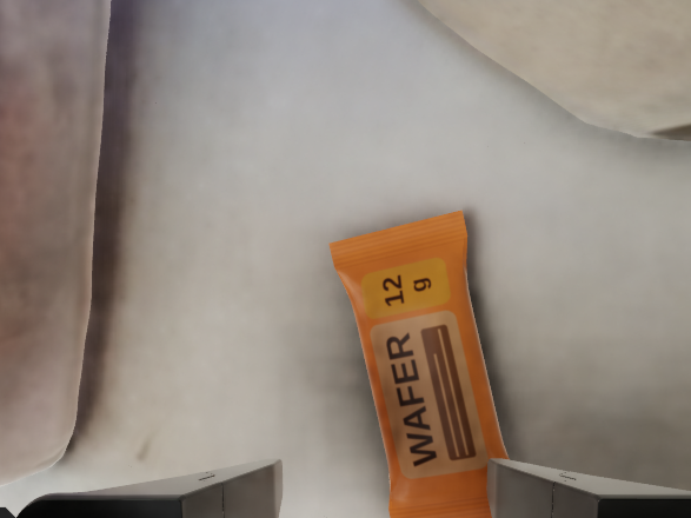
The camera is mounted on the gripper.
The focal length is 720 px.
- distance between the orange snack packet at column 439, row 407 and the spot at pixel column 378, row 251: 51 millimetres
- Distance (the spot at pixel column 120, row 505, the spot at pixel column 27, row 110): 147 millimetres
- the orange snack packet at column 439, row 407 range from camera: 211 millimetres
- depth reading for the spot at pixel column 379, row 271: 221 millimetres
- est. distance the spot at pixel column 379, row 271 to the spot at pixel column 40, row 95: 117 millimetres
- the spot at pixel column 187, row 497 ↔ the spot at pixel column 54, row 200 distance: 142 millimetres
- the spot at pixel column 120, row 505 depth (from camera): 121 millimetres
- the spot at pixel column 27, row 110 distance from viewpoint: 224 millimetres
